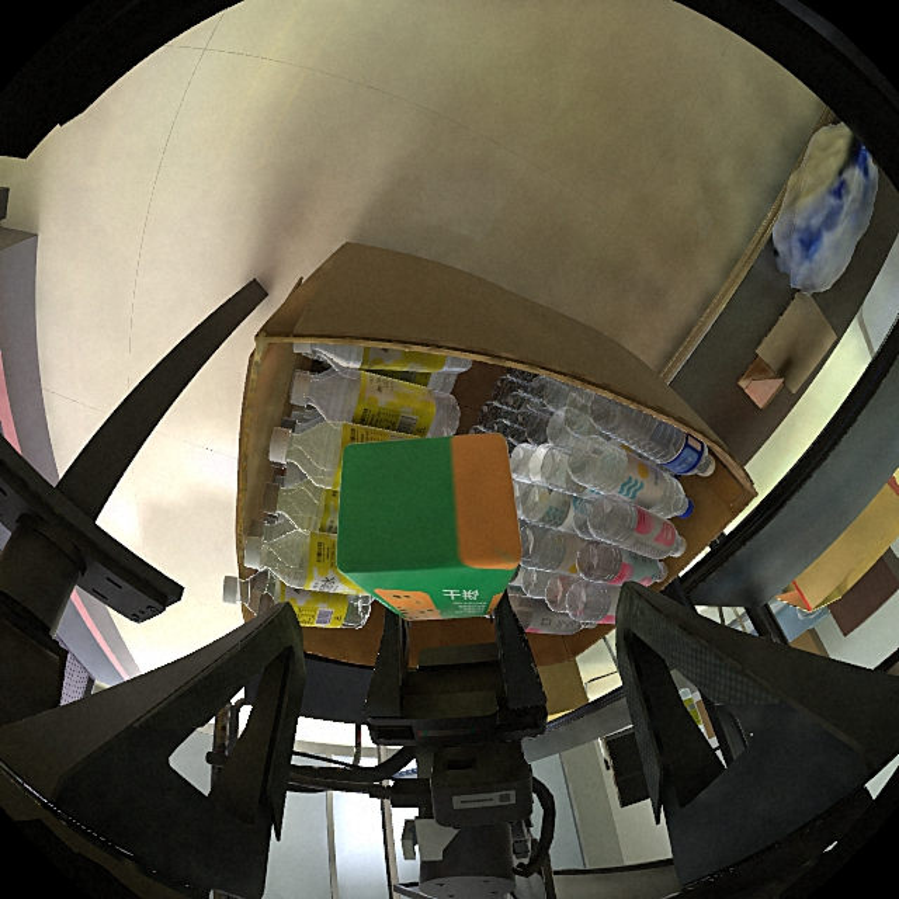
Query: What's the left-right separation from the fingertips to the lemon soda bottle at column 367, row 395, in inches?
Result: That's 2.9in left.
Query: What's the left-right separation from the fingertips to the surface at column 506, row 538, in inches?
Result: That's 0.6in right.
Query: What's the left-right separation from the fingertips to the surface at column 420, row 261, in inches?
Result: That's 1.1in left.
